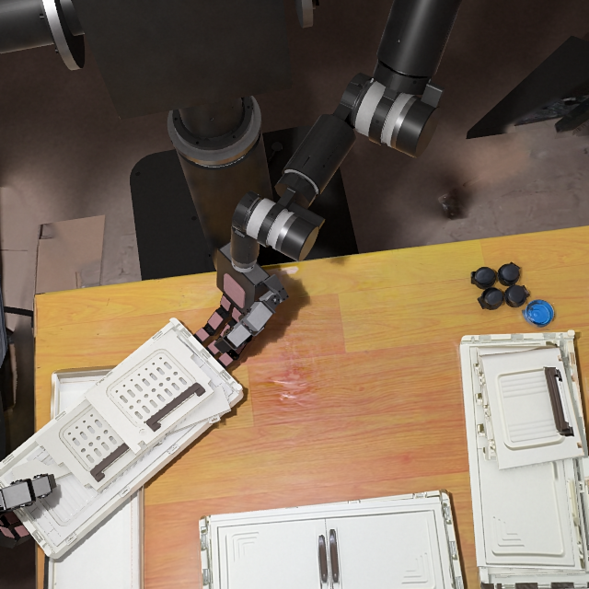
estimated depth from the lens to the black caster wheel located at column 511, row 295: 2.03 m
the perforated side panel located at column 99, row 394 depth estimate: 1.91 m
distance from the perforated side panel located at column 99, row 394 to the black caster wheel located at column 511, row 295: 0.86 m
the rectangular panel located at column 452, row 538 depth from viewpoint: 1.83 m
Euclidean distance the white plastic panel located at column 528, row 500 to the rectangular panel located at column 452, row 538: 0.16 m
